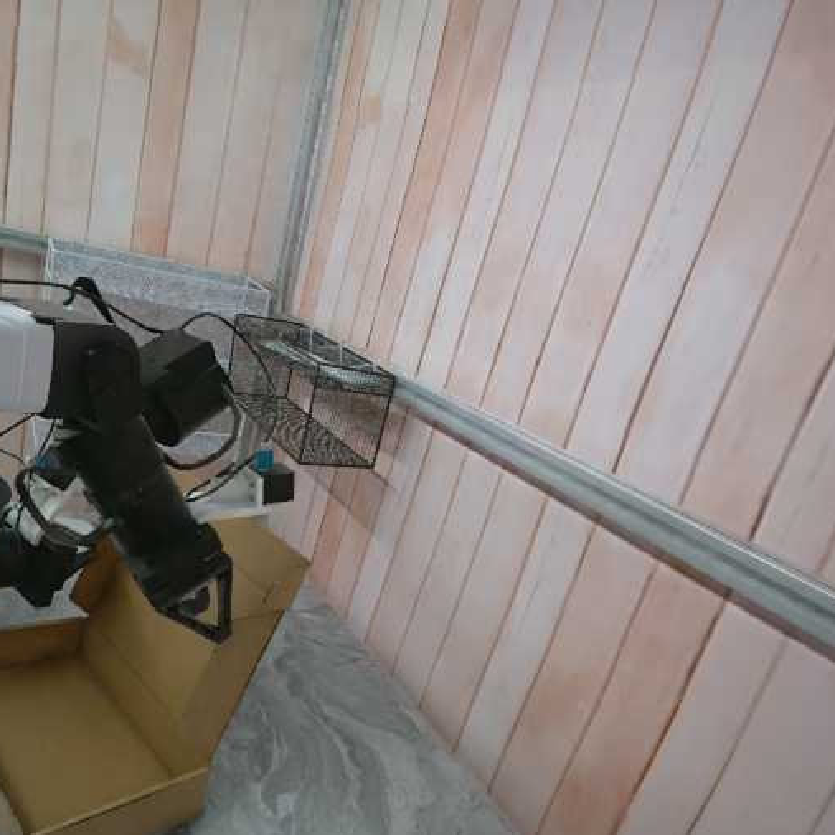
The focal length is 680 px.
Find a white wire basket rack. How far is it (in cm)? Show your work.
Position in the image: (147, 296)
Edges: (46, 270), (265, 315)
Size in the image = sqrt((265 - 46)^2 + (315 - 270)^2) = 224 px
Real size: about 33.2 cm
Distance from the camera = focal length * real size / size in the image = 680 * 33.2 / 224 = 100.8 cm
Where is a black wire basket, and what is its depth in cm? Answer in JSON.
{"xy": [334, 386], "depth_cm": 83.0}
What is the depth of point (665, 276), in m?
0.601
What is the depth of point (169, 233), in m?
1.133
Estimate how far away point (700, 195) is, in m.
0.578
